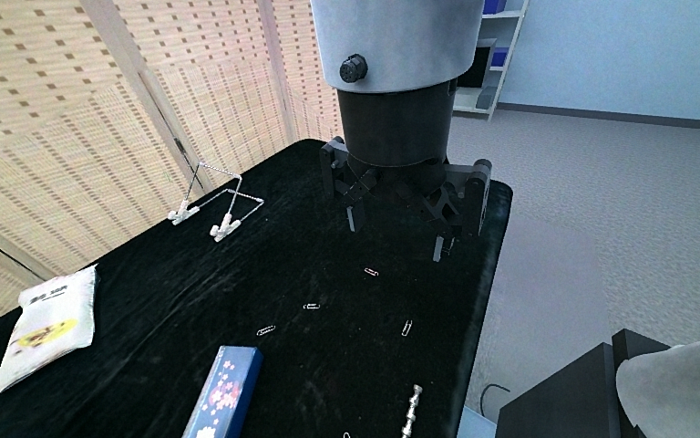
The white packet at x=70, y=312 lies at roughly 401 millimetres from the camera.
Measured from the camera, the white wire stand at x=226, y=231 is 552 millimetres away.
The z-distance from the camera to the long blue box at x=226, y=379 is 306 millimetres.
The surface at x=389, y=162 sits 155 millimetres from the camera.
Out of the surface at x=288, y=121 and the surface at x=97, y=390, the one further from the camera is the surface at x=288, y=121.
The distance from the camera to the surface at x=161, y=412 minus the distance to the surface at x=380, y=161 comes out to 158 millimetres.
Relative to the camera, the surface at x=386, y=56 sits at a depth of 109 millimetres.
